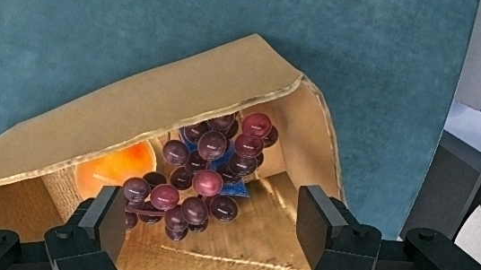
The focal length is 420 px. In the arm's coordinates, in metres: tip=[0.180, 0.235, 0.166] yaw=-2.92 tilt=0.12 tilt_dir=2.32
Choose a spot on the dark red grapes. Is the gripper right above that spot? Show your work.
Dark red grapes: pixel (165, 195)
Spot straight below the gripper: (196, 110)
Gap right in the image ≈ -0.022 m
Gap up in the image ≈ -0.057 m
Image right, in the arm's axes = (cos(yaw), sin(yaw)) = (cos(-2.92), sin(-2.92)) = (-0.976, -0.220)
Image up, in the arm's axes = (-sin(yaw), cos(yaw)) = (0.220, -0.976)
Move = gap right · image right + gap up · image up = -0.022 · (-0.976, -0.220) + (-0.057) · (0.220, -0.976) = (0.009, 0.060) m
Goal = tip + move = (0.180, 0.235) + (0.009, 0.060) = (0.189, 0.295) m
Length of the move = √(0.009² + 0.060²) = 0.061 m
Lined up (within 0.02 m)? 0.061 ≥ 0.02, so no
